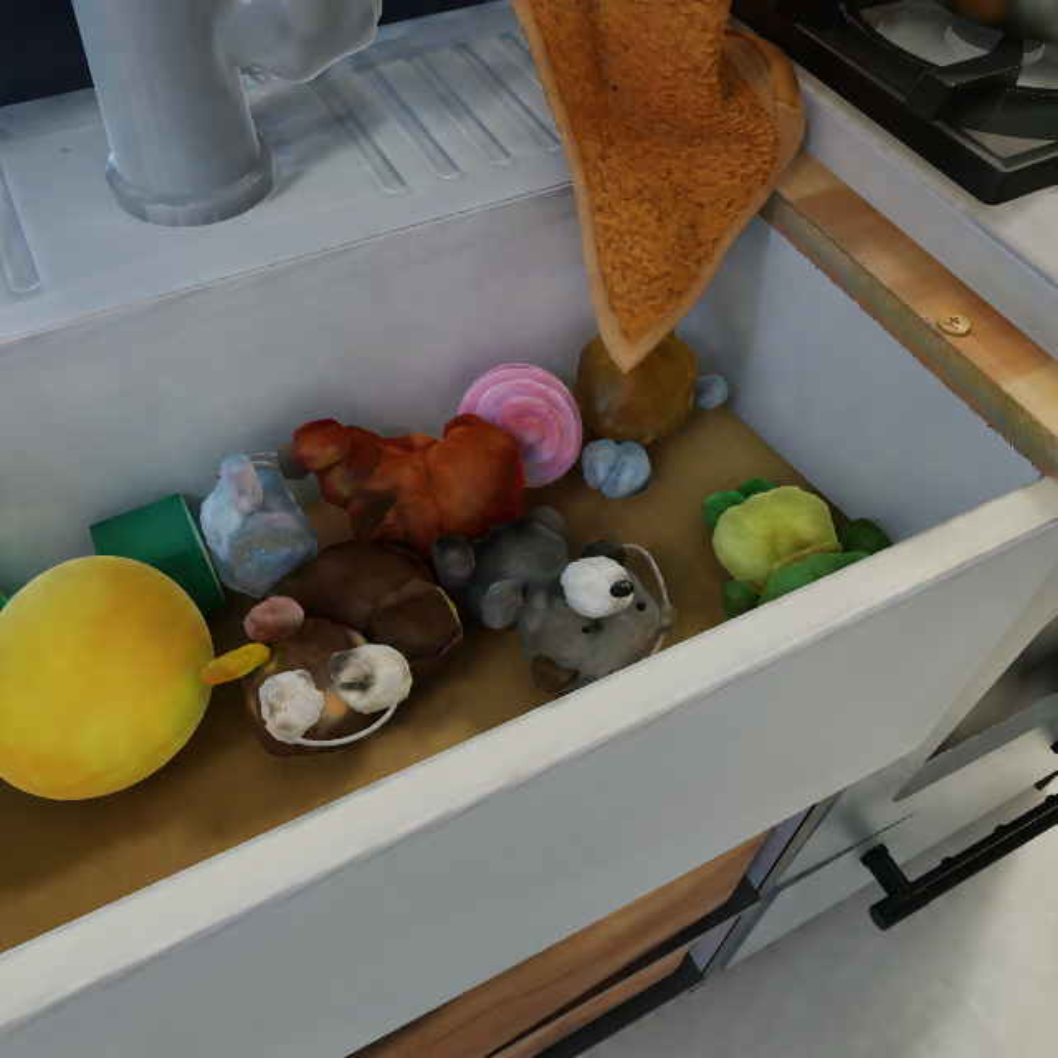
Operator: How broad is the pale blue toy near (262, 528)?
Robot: To grasp the pale blue toy near (262, 528), the gripper must open about 3.0 centimeters.
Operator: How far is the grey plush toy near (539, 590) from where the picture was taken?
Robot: The grey plush toy near (539, 590) lies at roughly 28.0 centimeters from the camera.
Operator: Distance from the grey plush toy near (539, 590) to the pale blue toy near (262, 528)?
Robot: The grey plush toy near (539, 590) lies at a distance from the pale blue toy near (262, 528) of about 8.5 centimeters.
